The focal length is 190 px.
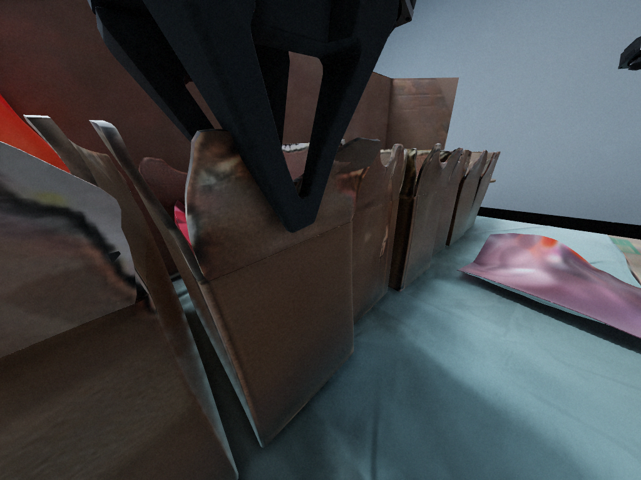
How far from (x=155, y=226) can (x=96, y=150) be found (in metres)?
0.11

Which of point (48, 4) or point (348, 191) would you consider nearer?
point (348, 191)

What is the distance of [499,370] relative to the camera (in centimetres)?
17.4

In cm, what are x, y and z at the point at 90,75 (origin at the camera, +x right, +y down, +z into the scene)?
(-27.3, -19.5, 22.2)

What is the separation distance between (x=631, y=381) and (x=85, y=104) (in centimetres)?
62.3

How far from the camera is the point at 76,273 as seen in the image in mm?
51

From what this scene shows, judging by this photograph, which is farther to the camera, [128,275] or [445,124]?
[445,124]

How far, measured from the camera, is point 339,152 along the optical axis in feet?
0.30

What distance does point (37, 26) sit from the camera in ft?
0.64

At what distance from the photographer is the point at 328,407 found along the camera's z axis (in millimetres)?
152

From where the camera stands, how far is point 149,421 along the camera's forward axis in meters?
0.07

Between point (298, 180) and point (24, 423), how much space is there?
4.21 inches

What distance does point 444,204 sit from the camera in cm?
34.4

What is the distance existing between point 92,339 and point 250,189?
6.4cm

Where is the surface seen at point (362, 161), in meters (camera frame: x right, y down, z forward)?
(0.024, -0.046, 0.109)

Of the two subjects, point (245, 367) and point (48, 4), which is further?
point (48, 4)

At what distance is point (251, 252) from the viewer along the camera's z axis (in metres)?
0.09
